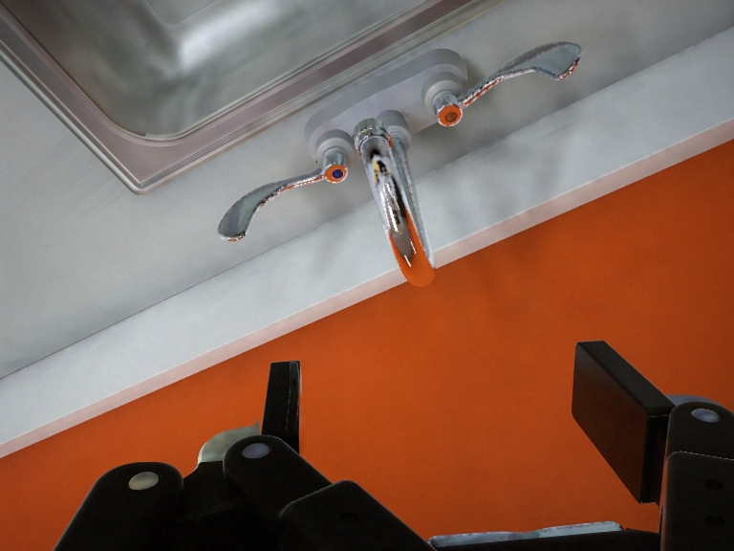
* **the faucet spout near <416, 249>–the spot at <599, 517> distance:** 19 cm
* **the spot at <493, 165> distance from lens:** 60 cm
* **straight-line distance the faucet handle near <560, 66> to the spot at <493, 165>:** 15 cm
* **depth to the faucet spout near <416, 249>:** 38 cm
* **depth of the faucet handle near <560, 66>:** 46 cm
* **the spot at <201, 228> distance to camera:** 66 cm
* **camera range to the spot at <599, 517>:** 39 cm
